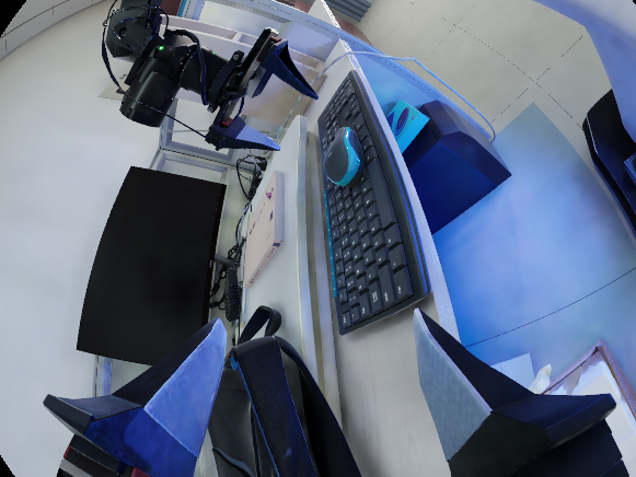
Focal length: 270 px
- farther of the pink book located at (x=272, y=223) and pixel (x=133, y=144): pixel (x=133, y=144)
- the pink book located at (x=272, y=223)–the black backpack located at (x=266, y=429) distance: 32.6 centimeters
- pixel (x=462, y=266) / the black computer monitor located at (x=153, y=262) distance: 106.8 centimeters
- greater camera distance (the black computer monitor located at (x=153, y=262), pixel (x=462, y=266)): pixel (x=462, y=266)
- camera-to-pixel (x=263, y=128) distance: 87.6 centimeters
- the black backpack located at (x=266, y=429) z-depth: 19.5 centimeters
